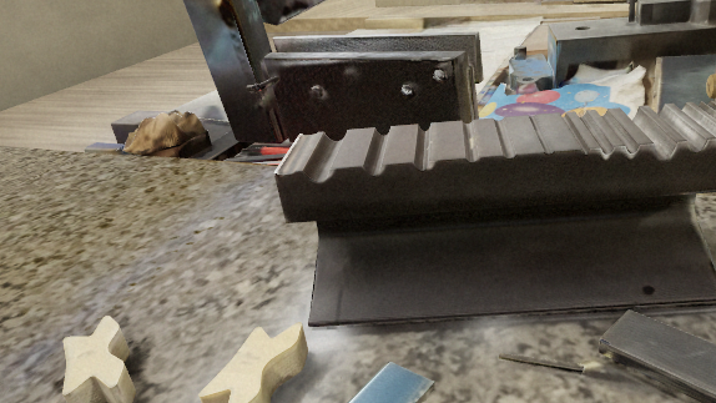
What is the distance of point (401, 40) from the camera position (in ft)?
1.701

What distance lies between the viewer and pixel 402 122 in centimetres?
52.9

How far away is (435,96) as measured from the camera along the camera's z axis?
0.496m

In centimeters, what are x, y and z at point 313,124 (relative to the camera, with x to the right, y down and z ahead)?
(-4.0, -7.4, 57.9)

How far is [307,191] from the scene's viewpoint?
0.307 meters

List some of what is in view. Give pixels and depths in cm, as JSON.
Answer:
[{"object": "dark grooved forming block", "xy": [595, 190], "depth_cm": 28.5}]

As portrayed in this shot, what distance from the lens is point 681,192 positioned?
0.280 metres

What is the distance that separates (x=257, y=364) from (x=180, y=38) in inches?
43.13

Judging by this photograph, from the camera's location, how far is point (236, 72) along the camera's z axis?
0.574 meters

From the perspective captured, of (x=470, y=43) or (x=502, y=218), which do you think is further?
(x=470, y=43)

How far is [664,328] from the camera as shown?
24.9 cm

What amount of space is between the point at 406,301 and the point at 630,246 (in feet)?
0.410

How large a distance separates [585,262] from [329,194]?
141 mm

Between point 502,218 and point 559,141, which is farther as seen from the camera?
point 502,218

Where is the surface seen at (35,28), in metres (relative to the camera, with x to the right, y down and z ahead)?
(-0.492, -0.267, 0.981)

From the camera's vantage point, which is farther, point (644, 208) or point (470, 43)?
point (470, 43)

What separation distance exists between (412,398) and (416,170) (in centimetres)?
11.0

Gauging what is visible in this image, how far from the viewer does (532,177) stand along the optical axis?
287mm
